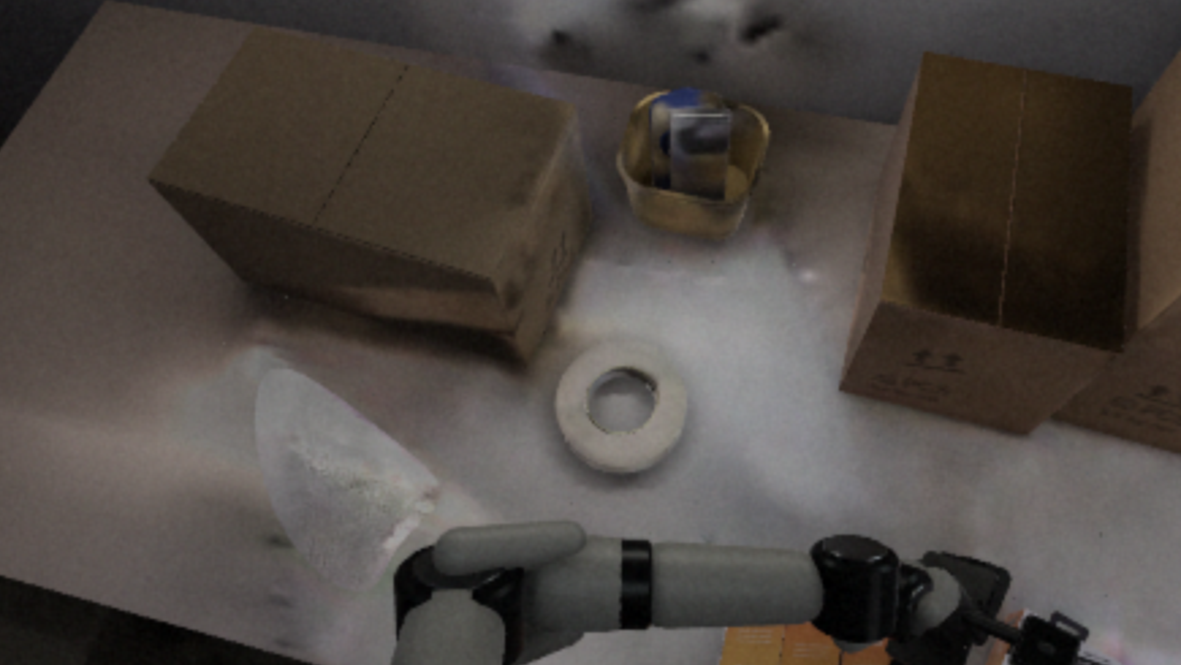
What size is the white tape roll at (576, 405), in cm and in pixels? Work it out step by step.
Real size ≈ 15.9 cm
Edges: (553, 405), (686, 405)
Size in the image = 686 - 553 = 133 px
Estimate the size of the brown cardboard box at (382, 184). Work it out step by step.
Real size ≈ 47.8 cm
Edges: (184, 123), (580, 245)
Size in the image = √((580 - 184)² + (245 - 123)²) = 414 px
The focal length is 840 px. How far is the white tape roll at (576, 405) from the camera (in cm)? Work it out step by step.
Depth = focal length · real size / size in the image = 840 · 15.9 / 133 = 100.4 cm
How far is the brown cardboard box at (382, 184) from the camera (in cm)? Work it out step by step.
Depth = focal length · real size / size in the image = 840 · 47.8 / 414 = 97.0 cm
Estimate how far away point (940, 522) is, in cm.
95.2
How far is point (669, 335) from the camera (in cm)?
107.3
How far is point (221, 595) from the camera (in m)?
0.95
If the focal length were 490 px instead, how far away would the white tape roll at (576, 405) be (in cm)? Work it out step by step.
Depth = focal length · real size / size in the image = 490 · 15.9 / 133 = 58.6 cm
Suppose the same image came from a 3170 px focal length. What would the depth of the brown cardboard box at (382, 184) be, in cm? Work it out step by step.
Depth = focal length · real size / size in the image = 3170 · 47.8 / 414 = 366.0 cm
